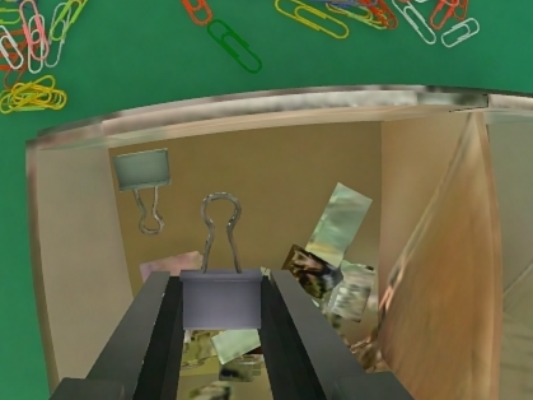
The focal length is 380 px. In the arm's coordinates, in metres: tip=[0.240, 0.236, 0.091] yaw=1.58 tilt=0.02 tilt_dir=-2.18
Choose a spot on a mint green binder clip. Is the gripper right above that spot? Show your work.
Mint green binder clip: pixel (155, 161)
Spot straight below the gripper: (220, 246)
Offset right in the picture ≈ -0.020 m
Offset up in the picture ≈ 0.029 m
Picture right, in the arm's axes = (cos(yaw), sin(yaw)) = (cos(1.58), sin(1.58)) = (-0.009, 1.000)
Picture up, in the arm's axes = (-sin(yaw), cos(yaw)) = (-1.000, -0.009)
Move = offset right × picture right + offset up × picture up = -0.020 × (-0.009, 1.000) + 0.029 × (-1.000, -0.009) = (-0.029, -0.020) m
Target = tip + move = (0.240, 0.236) + (-0.029, -0.020) = (0.211, 0.216) m
Distance to move = √((-0.029)² + (-0.020)²) = 0.035 m
Lined up (within 0.02 m)? 0.035 ≥ 0.02, so no
